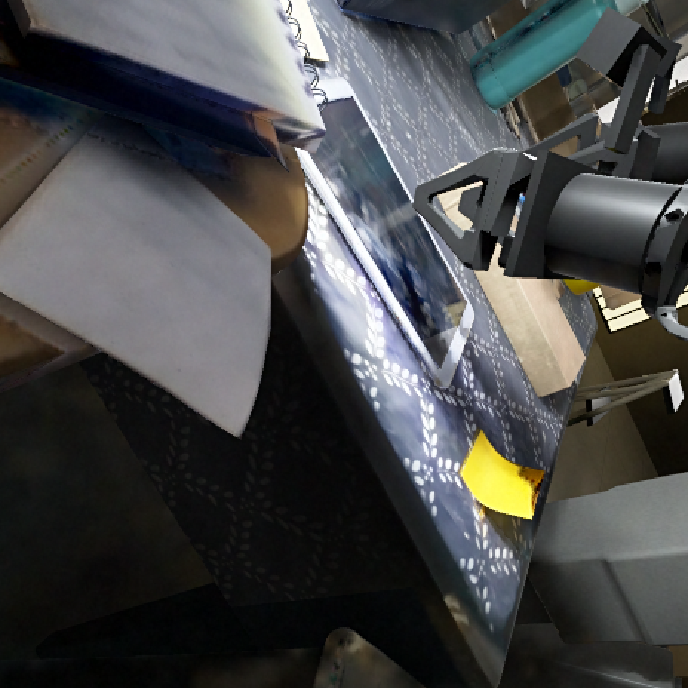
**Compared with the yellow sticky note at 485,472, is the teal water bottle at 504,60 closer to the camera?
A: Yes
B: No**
B

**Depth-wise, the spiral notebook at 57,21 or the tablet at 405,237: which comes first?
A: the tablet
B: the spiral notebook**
B

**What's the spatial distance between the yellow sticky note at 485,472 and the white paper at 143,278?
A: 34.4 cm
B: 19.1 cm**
A

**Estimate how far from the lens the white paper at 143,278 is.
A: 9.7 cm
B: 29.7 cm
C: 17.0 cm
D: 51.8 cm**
C

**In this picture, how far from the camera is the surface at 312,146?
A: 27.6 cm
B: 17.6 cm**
A

